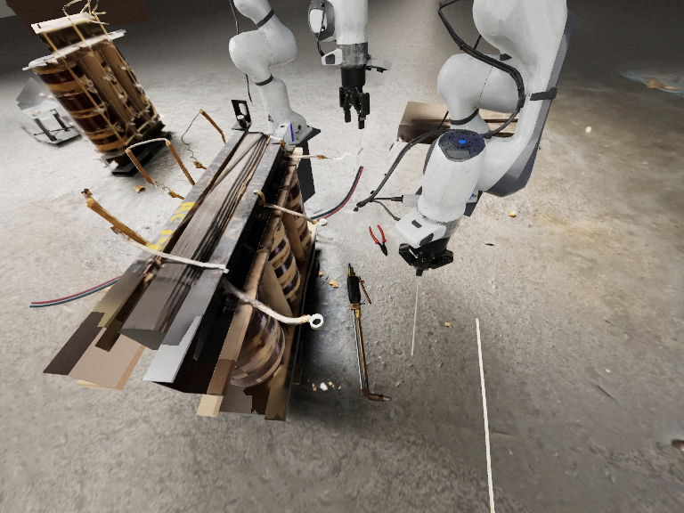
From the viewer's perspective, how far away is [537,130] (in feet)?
1.291

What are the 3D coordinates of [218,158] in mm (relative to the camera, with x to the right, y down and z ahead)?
(-355, -283, 712)

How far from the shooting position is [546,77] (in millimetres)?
361

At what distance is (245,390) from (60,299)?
1.013 meters

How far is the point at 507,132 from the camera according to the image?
166.5 cm

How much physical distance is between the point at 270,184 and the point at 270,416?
0.665 meters

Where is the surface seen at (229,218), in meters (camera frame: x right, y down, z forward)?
(-0.245, -0.082, 0.539)

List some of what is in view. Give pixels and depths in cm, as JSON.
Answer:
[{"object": "transformer", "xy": [114, 93], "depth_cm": 159.2}, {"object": "blowtorch", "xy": [353, 300], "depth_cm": 100.1}]

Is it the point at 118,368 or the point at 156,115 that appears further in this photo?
the point at 156,115

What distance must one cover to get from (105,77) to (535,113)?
2283mm

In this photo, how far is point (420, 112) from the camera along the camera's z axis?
1.948 m

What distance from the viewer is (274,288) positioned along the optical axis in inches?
28.40

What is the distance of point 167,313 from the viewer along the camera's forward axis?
15.87 inches

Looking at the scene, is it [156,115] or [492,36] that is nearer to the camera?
[492,36]

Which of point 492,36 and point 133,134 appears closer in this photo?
point 492,36

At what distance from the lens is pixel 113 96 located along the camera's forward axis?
1591mm

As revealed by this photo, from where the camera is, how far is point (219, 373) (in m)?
0.411

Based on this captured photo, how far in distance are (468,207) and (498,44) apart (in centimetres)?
52.2
